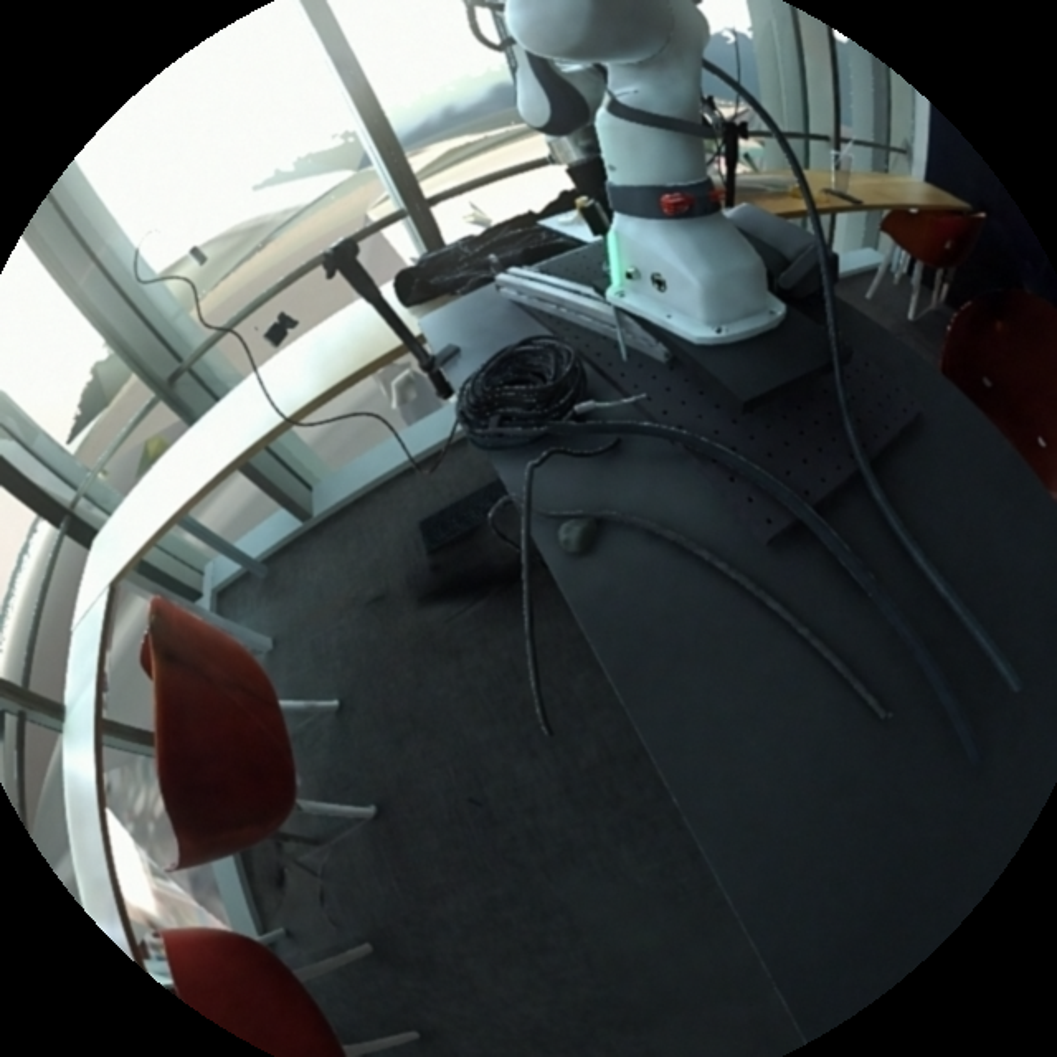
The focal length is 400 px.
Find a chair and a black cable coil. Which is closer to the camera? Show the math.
Chair: pixel (200, 684), depth ≈ 54.4 cm
Black cable coil: pixel (488, 392), depth ≈ 40.7 cm
Compare the depths: 40.7 < 54.4
Closer: black cable coil
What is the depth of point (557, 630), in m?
1.129
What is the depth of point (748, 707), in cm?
24.5
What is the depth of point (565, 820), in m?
0.855
